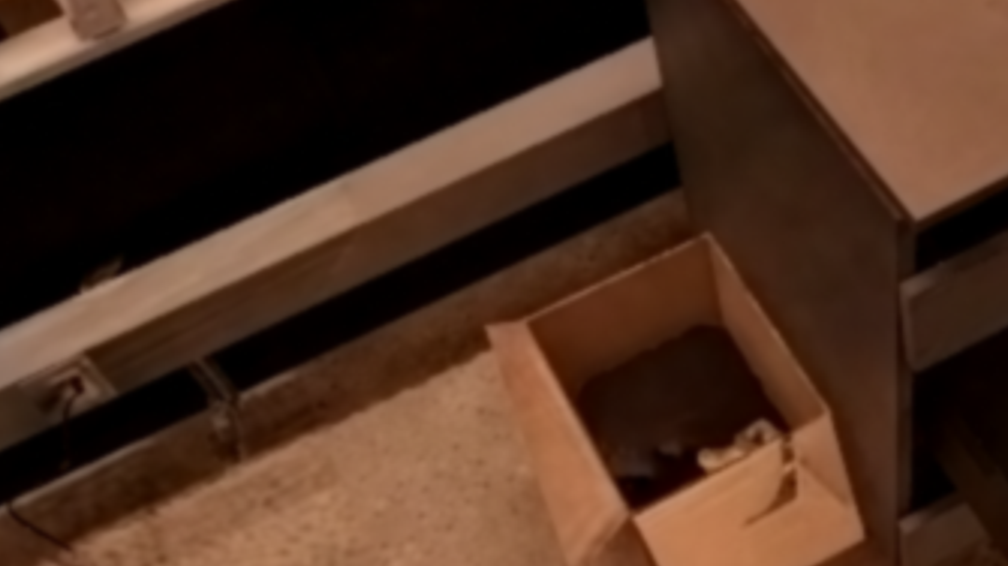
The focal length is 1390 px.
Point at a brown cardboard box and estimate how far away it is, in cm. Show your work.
Location: (540, 362)
Endpoints: (545, 495), (812, 383)
Span in pixels = √((812 − 545)² + (495 − 383)²) = 290 px
Real span ≈ 34.9 cm
Depth = focal length × real span / span in pixels = 1390 × 34.9 / 290 = 167.3 cm
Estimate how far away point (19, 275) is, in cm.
176.1
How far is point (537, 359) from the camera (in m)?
1.733
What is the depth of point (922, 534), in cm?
168.9
